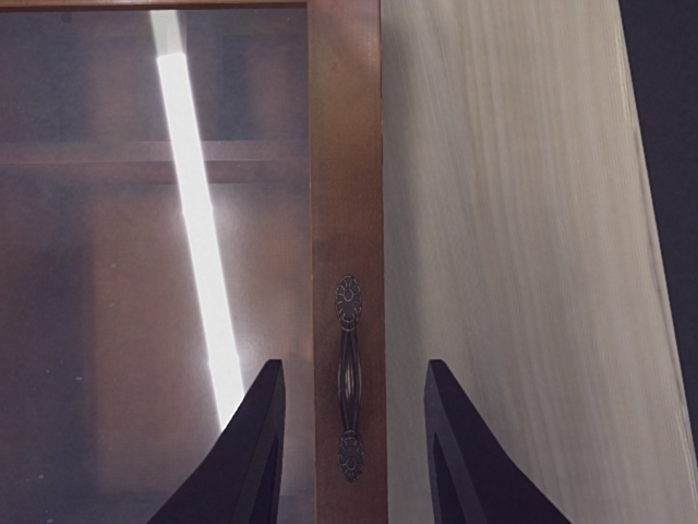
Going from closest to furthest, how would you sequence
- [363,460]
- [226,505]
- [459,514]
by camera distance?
[226,505] → [459,514] → [363,460]

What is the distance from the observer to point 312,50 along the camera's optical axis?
6.16 inches

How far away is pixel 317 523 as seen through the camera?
15.7 cm

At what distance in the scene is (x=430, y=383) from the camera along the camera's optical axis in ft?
0.382

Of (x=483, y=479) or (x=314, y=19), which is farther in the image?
(x=314, y=19)

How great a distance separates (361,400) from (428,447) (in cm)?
3.3

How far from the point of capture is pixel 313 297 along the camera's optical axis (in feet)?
0.514

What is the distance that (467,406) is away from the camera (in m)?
0.100

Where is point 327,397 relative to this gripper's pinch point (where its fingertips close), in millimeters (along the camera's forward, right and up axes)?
(34, -8, -14)

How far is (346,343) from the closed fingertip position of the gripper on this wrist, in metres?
0.030

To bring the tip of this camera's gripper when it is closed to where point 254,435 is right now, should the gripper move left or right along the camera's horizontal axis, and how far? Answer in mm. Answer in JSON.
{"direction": "left", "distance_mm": 18}

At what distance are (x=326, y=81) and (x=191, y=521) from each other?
122 millimetres

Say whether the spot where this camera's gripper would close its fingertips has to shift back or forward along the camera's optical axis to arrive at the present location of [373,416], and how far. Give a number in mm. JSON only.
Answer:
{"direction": "forward", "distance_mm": 34}

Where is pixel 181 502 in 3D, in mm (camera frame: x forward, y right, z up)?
(77, -24, -35)

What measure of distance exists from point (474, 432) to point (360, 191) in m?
0.083

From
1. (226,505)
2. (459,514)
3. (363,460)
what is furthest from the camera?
(363,460)

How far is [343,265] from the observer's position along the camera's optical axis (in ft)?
0.514

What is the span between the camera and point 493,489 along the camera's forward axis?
80mm

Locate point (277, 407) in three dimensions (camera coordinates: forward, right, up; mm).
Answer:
(111, -15, -30)

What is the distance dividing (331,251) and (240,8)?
77 millimetres

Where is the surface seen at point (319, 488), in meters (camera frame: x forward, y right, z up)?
(0.157, -0.009, -0.066)

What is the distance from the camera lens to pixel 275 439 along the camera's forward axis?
0.112 metres

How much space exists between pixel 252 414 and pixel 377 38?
0.370 feet

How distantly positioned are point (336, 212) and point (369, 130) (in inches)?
1.01

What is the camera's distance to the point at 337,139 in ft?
0.514

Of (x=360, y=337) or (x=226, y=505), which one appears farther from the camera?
(x=360, y=337)

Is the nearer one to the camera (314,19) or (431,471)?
(431,471)
